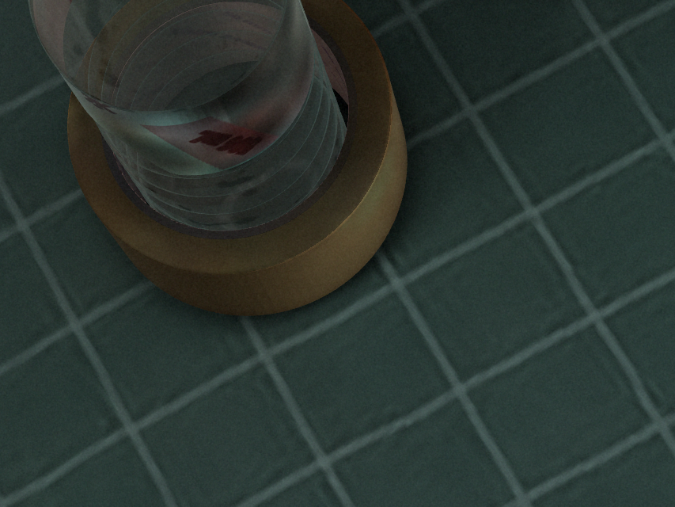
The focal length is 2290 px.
Give the depth of pixel (623, 70) relative to the camera. (in centimetres) Digits only.
=> 72.2
Distance of the yellowish tape roll at pixel (207, 261) from the lens in centimetres? Digits only.
=> 66.7
If I'm looking through this camera, how far away is pixel (630, 501) in centimetres? Digits only.
=> 68.4
Range to pixel (642, 182) in centimetres? Digits only.
=> 71.1
Taking depth into account, what's the distance between the yellowish tape roll at pixel (207, 261) and pixel (623, 70) in centimetres? Digits only.
=> 15.1
